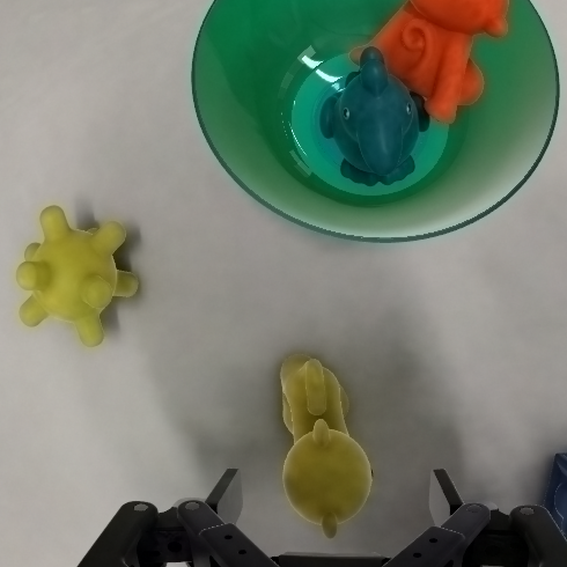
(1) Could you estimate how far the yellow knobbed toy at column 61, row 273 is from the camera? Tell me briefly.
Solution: Around 200 mm.
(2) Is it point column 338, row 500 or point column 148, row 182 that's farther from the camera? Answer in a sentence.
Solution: The farther one is point column 148, row 182.
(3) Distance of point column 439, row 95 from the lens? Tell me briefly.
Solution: Roughly 175 mm.
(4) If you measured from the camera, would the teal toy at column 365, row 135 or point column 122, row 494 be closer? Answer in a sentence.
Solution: The teal toy at column 365, row 135 is in front.
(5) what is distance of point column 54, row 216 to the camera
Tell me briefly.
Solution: About 204 mm.
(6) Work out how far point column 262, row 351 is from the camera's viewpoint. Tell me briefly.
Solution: 243 mm, roughly.
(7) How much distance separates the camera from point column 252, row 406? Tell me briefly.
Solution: 244 mm from the camera.
